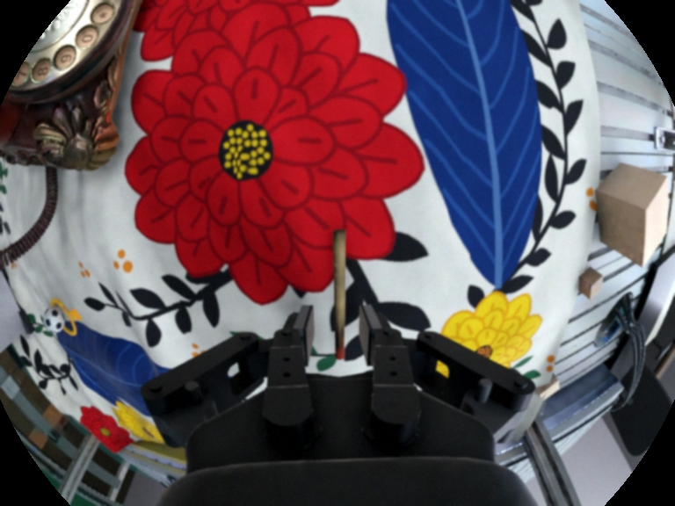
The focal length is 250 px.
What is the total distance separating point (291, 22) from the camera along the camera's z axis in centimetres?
9.8

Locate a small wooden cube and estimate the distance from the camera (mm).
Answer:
(591,284), 149 mm

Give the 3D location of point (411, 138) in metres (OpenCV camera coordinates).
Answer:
(0.041, -0.064, 0.127)

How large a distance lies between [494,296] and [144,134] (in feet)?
0.915

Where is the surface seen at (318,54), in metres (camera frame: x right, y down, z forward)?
(-0.010, -0.106, 0.106)

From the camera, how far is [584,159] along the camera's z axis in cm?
12.3

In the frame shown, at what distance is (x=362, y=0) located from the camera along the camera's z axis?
9.2 cm

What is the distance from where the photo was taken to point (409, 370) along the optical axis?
7.2 cm

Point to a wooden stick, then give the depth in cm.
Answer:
(338, 341), 17.8 cm

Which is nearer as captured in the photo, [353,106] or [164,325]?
[353,106]

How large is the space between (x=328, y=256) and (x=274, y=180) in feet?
0.179

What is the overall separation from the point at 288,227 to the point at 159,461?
0.530 metres

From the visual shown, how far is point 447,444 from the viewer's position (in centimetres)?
4.5

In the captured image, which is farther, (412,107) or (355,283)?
(355,283)

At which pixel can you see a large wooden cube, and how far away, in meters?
(617,217), 0.114 meters

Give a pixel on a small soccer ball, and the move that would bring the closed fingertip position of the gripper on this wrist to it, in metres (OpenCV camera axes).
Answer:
(59, 321), offset (-0.369, 0.049, 0.031)

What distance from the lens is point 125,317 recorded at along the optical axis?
0.183 metres

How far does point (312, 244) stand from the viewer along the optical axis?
0.148 m

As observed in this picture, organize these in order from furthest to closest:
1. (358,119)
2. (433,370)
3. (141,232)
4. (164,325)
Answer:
(164,325), (141,232), (358,119), (433,370)

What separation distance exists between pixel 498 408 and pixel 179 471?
1.689 ft

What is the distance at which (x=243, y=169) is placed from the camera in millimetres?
131
